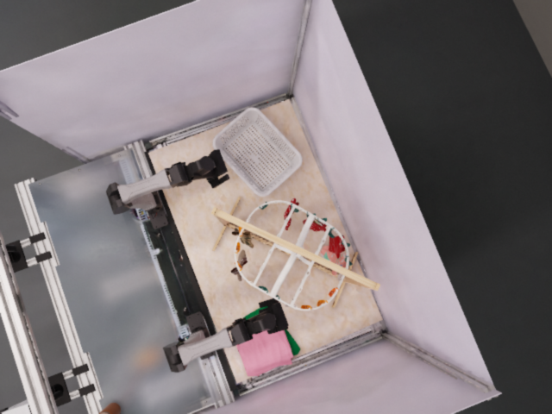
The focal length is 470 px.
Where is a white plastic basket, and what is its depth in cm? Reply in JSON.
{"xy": [249, 182], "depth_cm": 207.4}
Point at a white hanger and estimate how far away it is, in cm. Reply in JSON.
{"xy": [272, 293], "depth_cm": 162.5}
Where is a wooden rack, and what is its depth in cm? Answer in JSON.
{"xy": [367, 284], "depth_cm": 153.3}
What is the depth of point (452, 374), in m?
1.378
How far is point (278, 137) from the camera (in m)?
2.111
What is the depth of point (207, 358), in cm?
206.2
